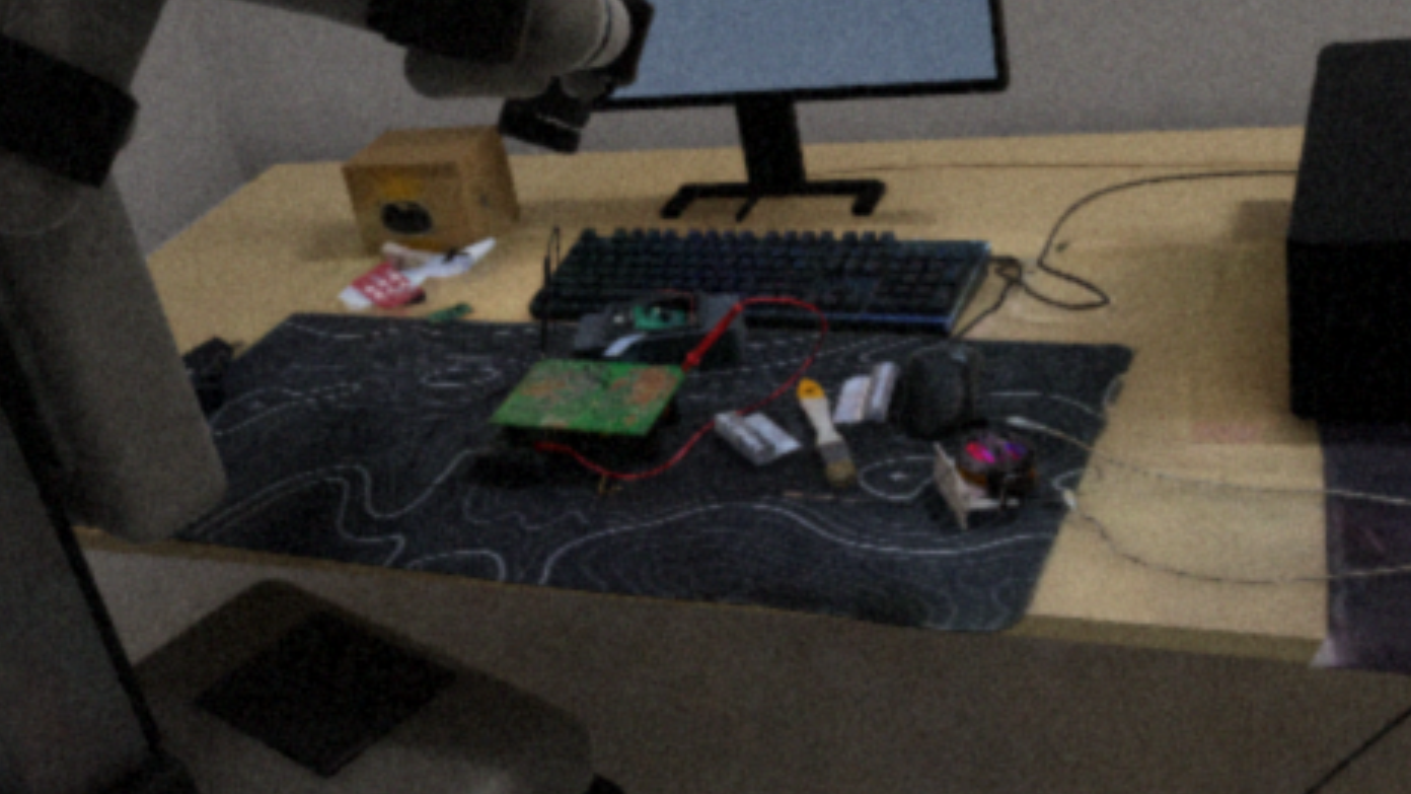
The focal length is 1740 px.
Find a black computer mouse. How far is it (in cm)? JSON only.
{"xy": [947, 406], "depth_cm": 139.3}
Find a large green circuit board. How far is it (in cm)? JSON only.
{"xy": [615, 397], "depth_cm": 146.9}
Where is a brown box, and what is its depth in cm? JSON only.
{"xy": [448, 205], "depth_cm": 190.9}
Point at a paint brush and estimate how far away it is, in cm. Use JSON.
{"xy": [834, 448], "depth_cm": 139.2}
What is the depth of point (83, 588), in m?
1.28
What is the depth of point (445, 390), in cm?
165.1
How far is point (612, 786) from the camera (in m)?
1.47
